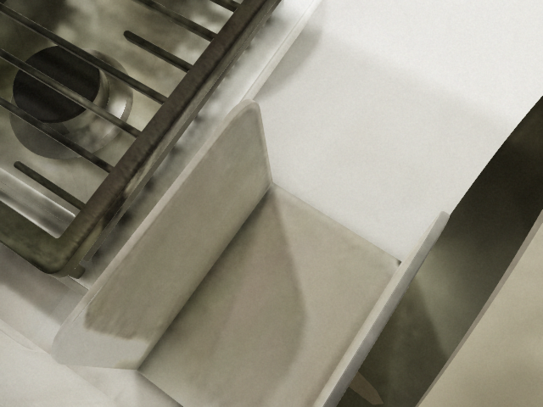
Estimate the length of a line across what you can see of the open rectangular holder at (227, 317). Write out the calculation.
Physical size: about 12.8 cm
Opposite edges: (141, 223), (367, 355)
Apparent size = sqrt((367 - 141)^2 + (355 - 223)^2) = 262 px
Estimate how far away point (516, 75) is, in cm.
45.7
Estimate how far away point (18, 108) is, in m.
0.419
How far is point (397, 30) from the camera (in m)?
0.479
